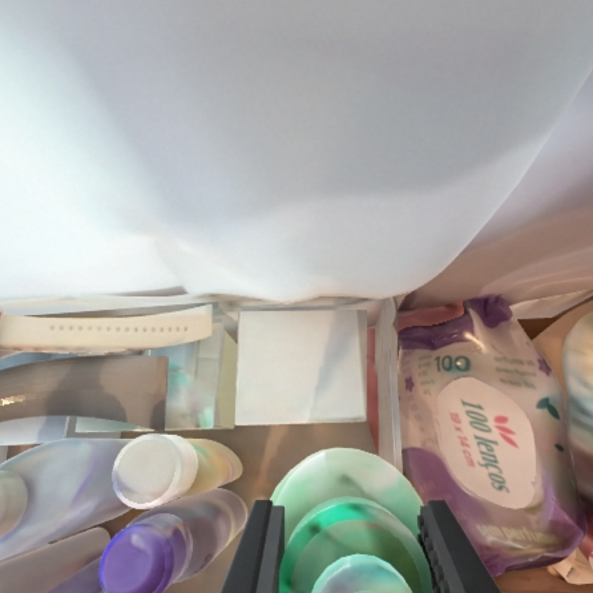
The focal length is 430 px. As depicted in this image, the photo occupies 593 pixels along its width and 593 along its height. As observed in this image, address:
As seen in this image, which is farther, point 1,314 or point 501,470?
point 501,470

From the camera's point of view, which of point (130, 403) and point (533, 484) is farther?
point (533, 484)

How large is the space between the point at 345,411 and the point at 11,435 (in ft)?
0.717

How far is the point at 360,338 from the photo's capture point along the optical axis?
0.980 ft

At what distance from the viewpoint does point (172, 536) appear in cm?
21.9

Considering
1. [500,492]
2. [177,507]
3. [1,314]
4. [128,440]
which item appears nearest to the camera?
[177,507]

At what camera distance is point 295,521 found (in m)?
0.113

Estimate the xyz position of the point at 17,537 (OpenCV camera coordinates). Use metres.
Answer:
(-0.135, 0.118, 0.222)

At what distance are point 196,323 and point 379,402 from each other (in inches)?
6.47

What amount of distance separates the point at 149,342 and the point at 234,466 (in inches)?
4.83

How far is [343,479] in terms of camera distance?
11.8cm

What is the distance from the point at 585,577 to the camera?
331 millimetres

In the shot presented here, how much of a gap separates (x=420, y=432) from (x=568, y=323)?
0.538 feet

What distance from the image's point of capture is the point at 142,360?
0.275 metres

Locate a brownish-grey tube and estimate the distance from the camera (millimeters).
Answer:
(11, 395), 278 millimeters

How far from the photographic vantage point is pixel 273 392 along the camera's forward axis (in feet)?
0.952

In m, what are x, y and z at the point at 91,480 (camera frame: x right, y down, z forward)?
(-0.112, 0.101, 0.247)

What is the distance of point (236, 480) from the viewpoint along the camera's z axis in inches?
14.39
